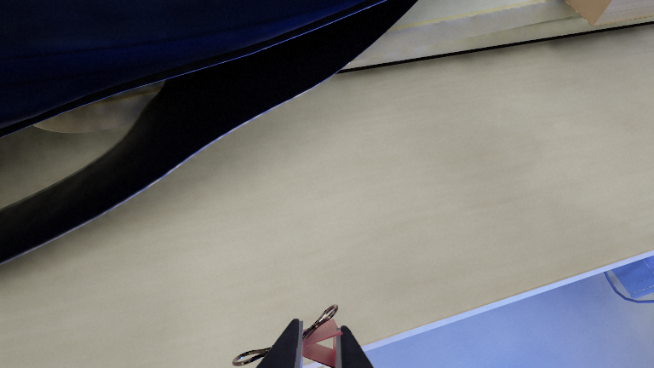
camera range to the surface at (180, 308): 17.1cm
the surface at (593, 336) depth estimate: 89.6cm
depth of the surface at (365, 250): 19.1cm
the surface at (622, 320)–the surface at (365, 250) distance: 108.2cm
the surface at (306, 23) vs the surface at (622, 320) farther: The surface at (622, 320)
